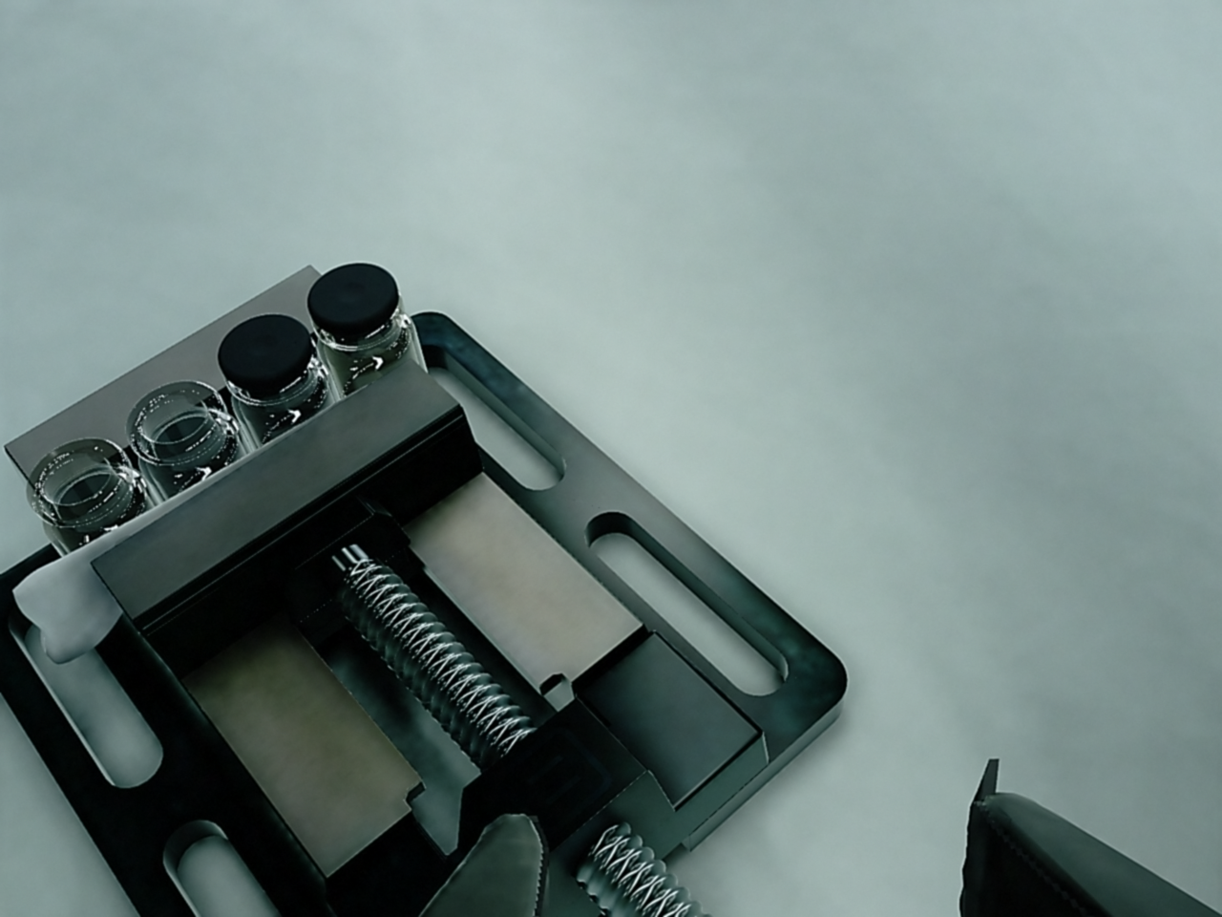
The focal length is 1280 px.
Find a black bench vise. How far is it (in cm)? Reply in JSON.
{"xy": [343, 507], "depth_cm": 25.7}
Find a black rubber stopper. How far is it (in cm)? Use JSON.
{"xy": [358, 299], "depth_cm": 26.6}
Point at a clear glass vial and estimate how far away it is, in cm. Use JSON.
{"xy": [191, 429], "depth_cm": 27.2}
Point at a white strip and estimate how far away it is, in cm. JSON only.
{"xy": [83, 616], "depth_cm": 25.1}
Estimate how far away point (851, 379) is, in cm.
32.1
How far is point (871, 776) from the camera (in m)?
0.26
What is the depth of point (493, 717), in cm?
22.8
